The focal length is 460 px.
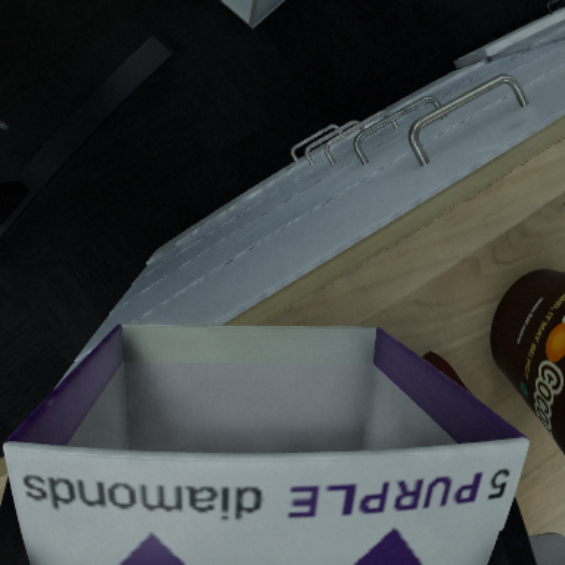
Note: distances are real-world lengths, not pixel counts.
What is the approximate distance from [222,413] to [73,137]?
0.929 m

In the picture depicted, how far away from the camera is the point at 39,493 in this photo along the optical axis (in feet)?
0.179

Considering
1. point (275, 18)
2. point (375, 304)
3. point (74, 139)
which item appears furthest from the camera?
point (275, 18)

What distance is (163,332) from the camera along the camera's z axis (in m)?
0.131

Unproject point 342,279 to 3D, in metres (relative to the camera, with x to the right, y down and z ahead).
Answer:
(0.026, -0.001, 0.197)

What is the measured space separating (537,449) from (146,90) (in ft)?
3.295

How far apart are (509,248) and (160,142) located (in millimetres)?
924

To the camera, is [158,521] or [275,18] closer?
[158,521]

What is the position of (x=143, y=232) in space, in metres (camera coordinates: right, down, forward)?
(-0.320, -0.120, 1.033)

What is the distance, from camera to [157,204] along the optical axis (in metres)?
1.022

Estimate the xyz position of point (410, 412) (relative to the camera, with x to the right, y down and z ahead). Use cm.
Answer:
(3.3, 3.2, 10.9)

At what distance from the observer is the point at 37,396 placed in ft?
3.608

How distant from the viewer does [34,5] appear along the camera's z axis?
86.0 cm

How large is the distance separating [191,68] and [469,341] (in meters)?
0.949

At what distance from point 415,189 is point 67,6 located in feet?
3.388

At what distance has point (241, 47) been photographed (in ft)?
3.140

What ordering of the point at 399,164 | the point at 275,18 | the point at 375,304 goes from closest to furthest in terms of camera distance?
the point at 375,304 → the point at 399,164 → the point at 275,18

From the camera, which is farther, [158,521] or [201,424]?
[201,424]

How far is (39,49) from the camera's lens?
891 millimetres

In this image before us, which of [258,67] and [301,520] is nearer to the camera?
[301,520]

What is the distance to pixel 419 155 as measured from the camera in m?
0.304

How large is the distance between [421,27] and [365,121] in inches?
25.13

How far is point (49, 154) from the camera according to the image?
0.884 m
